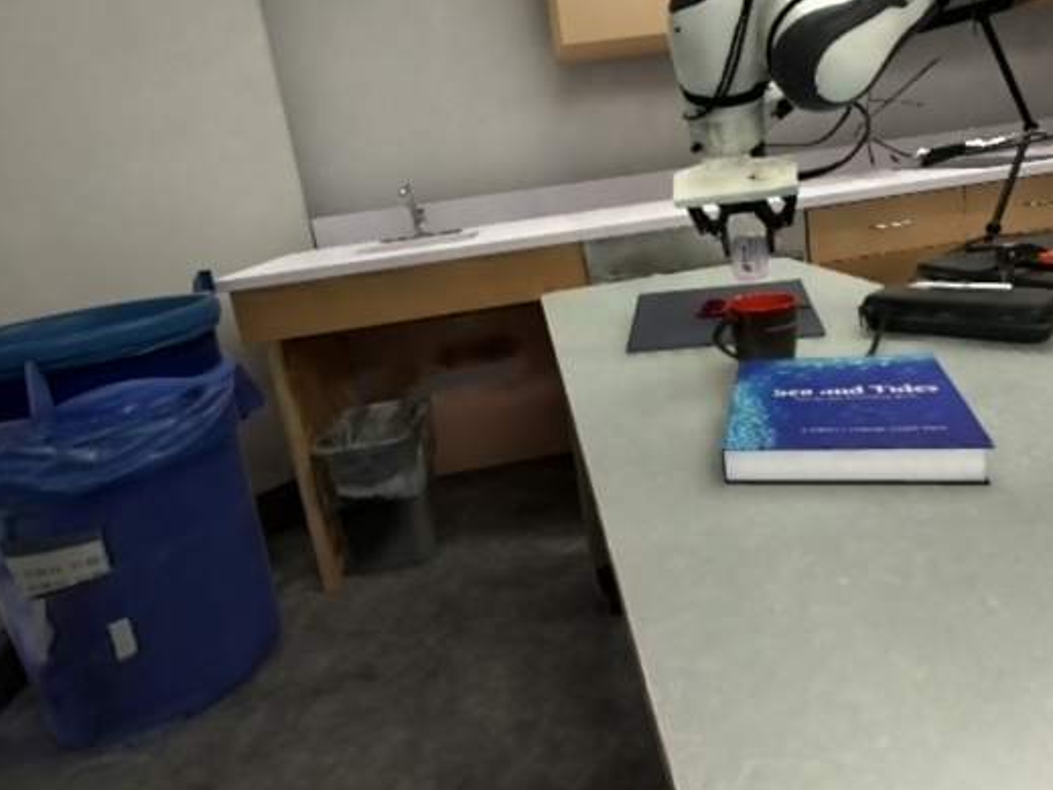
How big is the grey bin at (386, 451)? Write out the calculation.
Physical span ≈ 49.6 cm
Edge pixels: (367, 406), (394, 570)
Apparent span = √((394 − 367)² + (570 − 406)²) = 166 px
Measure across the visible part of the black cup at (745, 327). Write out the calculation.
Physical span ≈ 10.2 cm
Edge pixels: (714, 327), (797, 327)
Apparent span = 797 − 714 = 83 px
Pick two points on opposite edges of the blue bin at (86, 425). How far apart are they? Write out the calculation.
Physical span ≈ 97.4 cm
Edge pixels: (57, 315), (134, 741)
Apparent span = √((134 − 57)² + (741 − 315)²) = 433 px
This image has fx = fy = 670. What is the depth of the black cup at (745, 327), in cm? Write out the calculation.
Depth = focal length × physical span / apparent span = 670 × 10.2 / 83 = 82.3 cm
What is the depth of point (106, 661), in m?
1.33
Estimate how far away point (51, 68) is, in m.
1.71
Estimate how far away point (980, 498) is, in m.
0.50
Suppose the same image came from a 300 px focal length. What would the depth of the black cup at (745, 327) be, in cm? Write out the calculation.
Depth = focal length × physical span / apparent span = 300 × 10.2 / 83 = 36.9 cm
